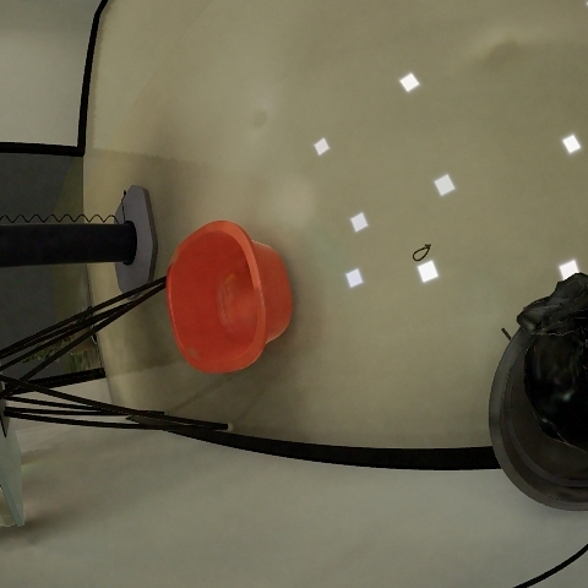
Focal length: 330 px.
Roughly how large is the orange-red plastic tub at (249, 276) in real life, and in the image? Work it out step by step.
True size ≈ 33.9 cm
Edge pixels: (210, 222), (246, 367)
Apparent size = √((246 − 210)² + (367 − 222)²) = 149 px
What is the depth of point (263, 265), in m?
0.714
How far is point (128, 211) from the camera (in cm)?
143.6
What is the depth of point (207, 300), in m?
0.979
